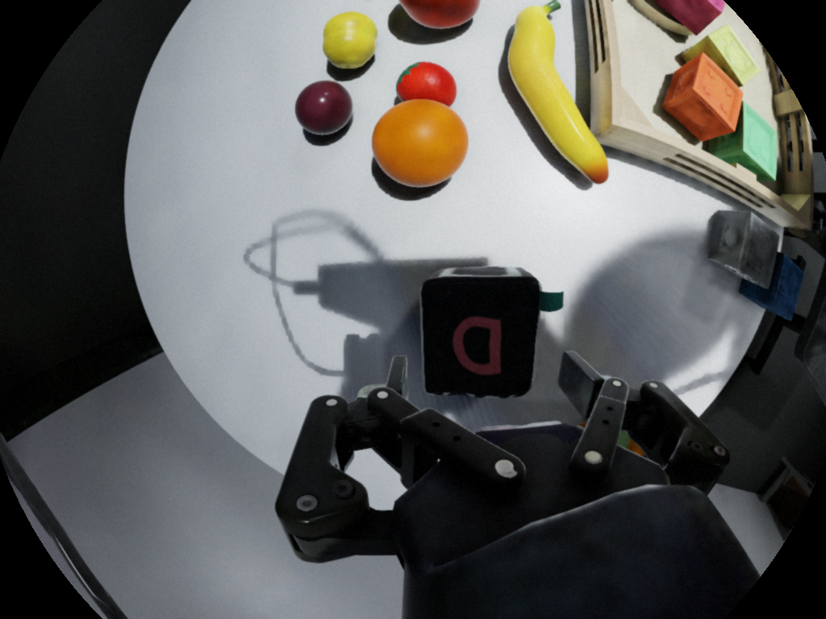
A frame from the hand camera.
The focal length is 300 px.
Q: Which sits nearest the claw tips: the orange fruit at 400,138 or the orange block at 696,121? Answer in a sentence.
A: Given the orange fruit at 400,138 and the orange block at 696,121, the closer one to the gripper is the orange fruit.
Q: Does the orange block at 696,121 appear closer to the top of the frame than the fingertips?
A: Yes.
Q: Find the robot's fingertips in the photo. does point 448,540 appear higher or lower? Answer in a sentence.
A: In the photo, point 448,540 appears lower than the robot's fingertips.
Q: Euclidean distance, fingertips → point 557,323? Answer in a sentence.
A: The straight-line distance between the gripper tips and point 557,323 is 12.1 cm.
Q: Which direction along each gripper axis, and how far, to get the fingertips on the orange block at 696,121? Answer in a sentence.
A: It's 20.3 cm right, 19.1 cm up and 3.3 cm forward in the gripper's frame.
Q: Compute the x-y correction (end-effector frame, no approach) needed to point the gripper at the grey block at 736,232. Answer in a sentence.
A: To center the grey block at 736,232 on the tool axis, the gripper moves 24.0 cm right and 9.7 cm up.
